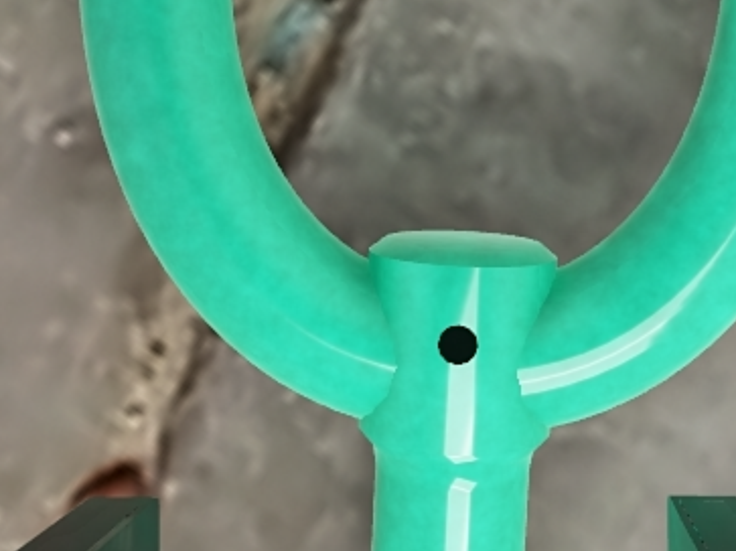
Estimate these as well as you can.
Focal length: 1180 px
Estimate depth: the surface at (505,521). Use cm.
The surface at (505,521) sits about 19.2 centimetres away.
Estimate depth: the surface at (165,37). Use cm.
The surface at (165,37) sits about 18.2 centimetres away.
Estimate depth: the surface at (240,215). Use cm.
The surface at (240,215) sits about 18.6 centimetres away.
